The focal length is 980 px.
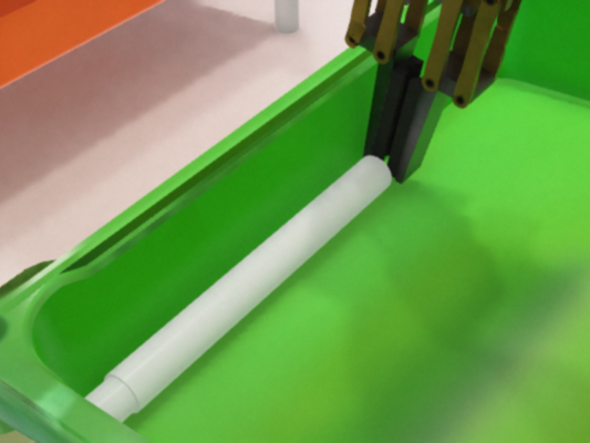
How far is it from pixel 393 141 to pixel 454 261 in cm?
7.8

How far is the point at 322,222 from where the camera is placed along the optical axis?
1.717 ft

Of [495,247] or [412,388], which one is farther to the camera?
[495,247]

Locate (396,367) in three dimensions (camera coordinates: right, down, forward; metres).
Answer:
(0.048, 0.069, 0.464)

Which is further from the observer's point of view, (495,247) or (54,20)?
(54,20)

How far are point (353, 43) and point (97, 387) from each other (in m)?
0.222

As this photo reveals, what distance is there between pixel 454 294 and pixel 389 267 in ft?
0.128

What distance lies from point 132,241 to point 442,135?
0.249 metres

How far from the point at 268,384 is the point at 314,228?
0.316 feet

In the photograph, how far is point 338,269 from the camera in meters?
0.522

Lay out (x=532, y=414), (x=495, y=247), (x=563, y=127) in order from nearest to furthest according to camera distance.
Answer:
(x=532, y=414) → (x=495, y=247) → (x=563, y=127)

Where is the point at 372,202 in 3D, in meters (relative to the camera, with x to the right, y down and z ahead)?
(0.045, -0.011, 0.567)

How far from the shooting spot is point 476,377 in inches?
17.94

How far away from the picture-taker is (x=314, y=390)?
1.495 feet

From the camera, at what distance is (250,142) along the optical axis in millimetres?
503

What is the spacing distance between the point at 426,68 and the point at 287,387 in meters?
0.175

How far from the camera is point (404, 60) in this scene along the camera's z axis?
1.737 ft

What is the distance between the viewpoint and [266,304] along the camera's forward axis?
50.4 centimetres

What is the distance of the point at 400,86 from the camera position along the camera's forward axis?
52.6 cm

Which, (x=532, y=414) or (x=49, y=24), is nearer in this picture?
(x=532, y=414)

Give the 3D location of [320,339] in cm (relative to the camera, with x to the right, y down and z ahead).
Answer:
(1.2, 5.8, 48.2)

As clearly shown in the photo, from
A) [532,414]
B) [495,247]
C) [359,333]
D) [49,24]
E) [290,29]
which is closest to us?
[532,414]

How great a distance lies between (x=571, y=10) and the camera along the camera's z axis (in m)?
0.616
